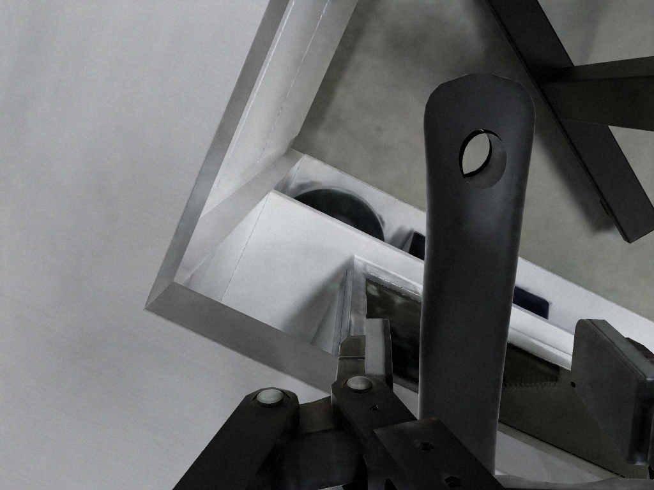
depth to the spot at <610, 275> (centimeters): 117.4
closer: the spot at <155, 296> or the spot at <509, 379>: spot at <155, 296>
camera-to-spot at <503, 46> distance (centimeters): 107.1
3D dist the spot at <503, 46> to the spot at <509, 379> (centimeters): 77.3
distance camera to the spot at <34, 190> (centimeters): 23.8
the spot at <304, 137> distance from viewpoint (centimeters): 114.1
